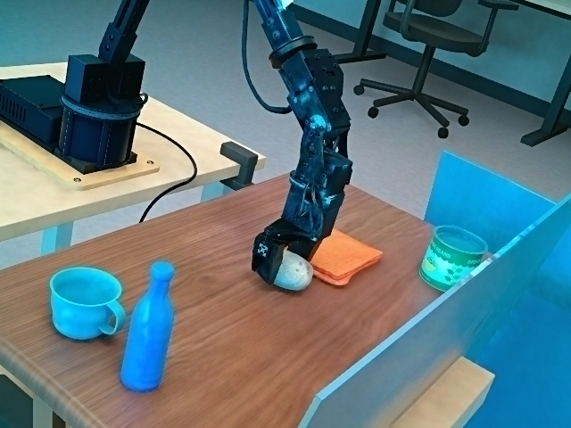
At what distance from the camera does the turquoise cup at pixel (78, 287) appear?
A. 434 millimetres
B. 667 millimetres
B.
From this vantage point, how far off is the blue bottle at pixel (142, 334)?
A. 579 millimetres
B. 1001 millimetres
A.
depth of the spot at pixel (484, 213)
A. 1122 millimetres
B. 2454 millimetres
A.
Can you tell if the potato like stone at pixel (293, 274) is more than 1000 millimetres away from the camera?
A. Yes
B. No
B.
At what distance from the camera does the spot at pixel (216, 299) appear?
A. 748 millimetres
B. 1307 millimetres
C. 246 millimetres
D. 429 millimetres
A.
